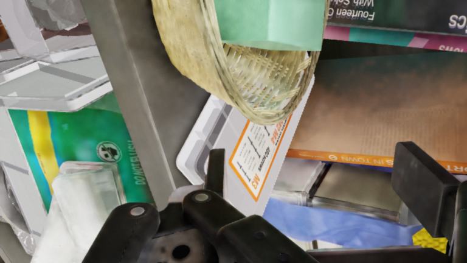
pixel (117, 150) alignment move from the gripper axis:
14.3 centimeters to the left / 8.1 centimeters down
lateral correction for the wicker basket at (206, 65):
left
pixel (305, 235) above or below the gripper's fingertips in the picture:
below
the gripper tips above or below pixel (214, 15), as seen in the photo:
below
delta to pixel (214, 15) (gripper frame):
4.0 centimeters to the left / 6.0 centimeters up / 1.1 centimeters forward
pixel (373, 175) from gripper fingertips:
17.9 centimeters
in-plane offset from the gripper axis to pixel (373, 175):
8.8 centimeters to the right / 7.9 centimeters down
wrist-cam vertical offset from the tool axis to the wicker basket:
3.5 centimeters up
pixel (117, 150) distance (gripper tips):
25.4 centimeters
